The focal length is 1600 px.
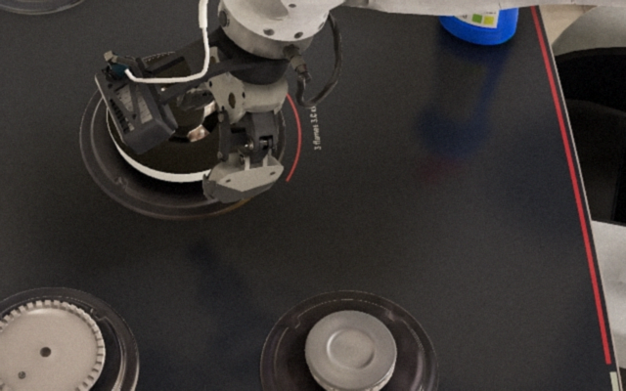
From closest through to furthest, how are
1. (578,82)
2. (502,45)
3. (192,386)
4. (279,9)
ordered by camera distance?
(279,9), (192,386), (502,45), (578,82)

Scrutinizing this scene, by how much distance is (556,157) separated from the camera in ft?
4.829

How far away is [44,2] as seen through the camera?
153.8 centimetres

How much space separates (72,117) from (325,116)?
0.233 metres

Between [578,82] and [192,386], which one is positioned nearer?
[192,386]

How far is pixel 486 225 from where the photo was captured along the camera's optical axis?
142.8cm

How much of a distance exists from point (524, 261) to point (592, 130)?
910mm

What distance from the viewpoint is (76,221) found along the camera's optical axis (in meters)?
1.410

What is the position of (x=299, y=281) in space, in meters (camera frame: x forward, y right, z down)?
(1.387, -0.011, 0.074)

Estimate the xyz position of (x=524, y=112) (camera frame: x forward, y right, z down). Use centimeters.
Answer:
(149.9, 19.8, -7.7)

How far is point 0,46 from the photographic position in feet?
4.961

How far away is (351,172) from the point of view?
1.452m

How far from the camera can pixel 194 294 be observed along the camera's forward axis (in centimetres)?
137.5

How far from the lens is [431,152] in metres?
1.469

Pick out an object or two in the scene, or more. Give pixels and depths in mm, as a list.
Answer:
- small burner cap [348, 358]: 1313 mm

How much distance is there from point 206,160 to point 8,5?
10.99 inches

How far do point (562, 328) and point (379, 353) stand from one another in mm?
171

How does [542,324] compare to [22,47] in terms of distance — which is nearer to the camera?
[542,324]
